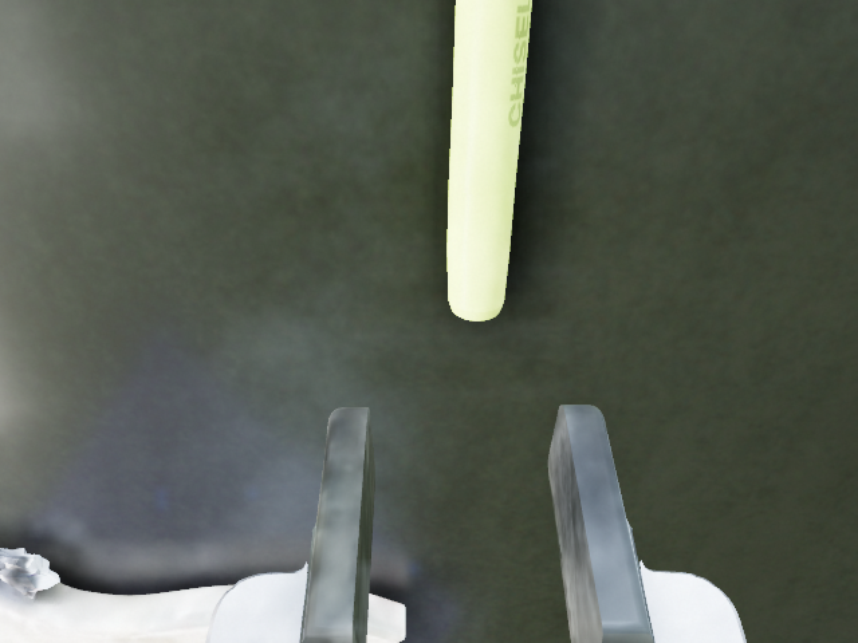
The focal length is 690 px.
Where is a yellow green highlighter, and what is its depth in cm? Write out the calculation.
Position in the image: (479, 59)
Endpoints: (450, 157), (517, 161)
Size in the image = sqrt((517 - 450)^2 + (161 - 157)^2) = 67 px
True size: about 1.3 cm
Distance from the camera = focal length * true size / size in the image = 690 * 1.3 / 67 = 13.4 cm
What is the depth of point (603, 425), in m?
0.11
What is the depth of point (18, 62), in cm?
13.9
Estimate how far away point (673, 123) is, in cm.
14.5
